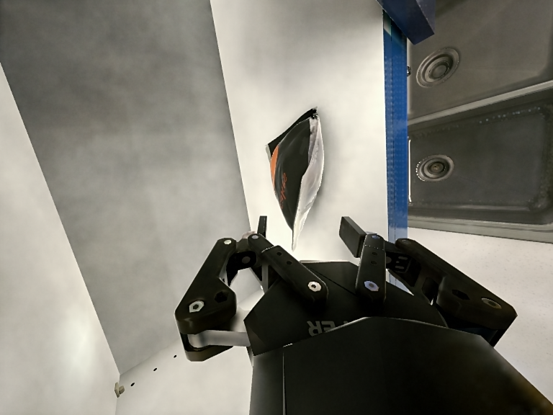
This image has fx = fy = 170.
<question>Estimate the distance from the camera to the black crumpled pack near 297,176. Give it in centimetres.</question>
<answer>19.8 cm.</answer>
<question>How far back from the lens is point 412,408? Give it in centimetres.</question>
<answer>2.7 cm.</answer>
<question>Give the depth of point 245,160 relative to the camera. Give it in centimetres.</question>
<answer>40.0 cm.</answer>
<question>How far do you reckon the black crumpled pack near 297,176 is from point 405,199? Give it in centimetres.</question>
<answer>15.3 cm.</answer>
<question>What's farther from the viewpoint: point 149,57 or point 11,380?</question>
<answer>Point 149,57.</answer>
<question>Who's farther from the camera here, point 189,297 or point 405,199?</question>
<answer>Point 405,199.</answer>
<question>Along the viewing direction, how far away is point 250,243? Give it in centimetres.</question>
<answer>11.5 cm.</answer>
